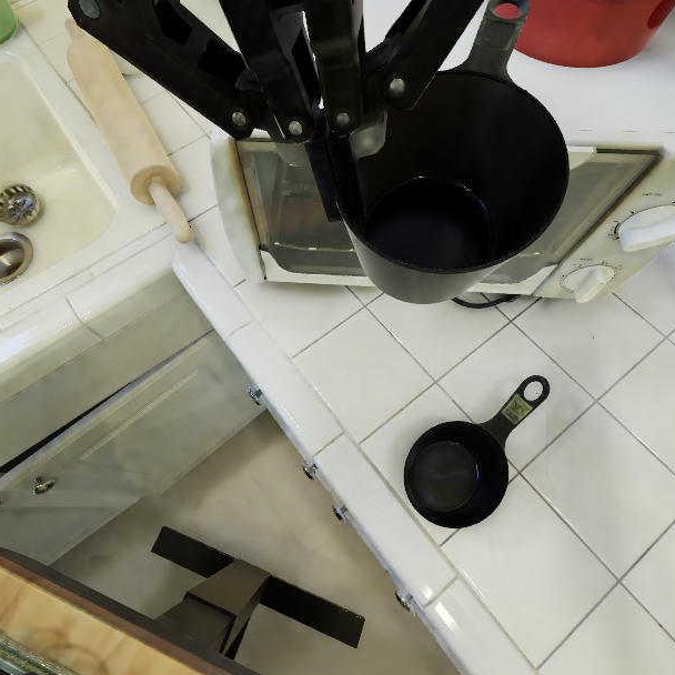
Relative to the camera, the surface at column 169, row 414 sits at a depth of 76 cm.
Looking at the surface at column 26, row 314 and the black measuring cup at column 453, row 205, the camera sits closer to the black measuring cup at column 453, row 205.
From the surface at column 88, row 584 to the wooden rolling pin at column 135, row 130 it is 125 cm.
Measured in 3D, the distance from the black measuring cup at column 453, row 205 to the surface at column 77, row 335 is 43 cm.
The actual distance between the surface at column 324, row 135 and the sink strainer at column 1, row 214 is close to 86 cm.
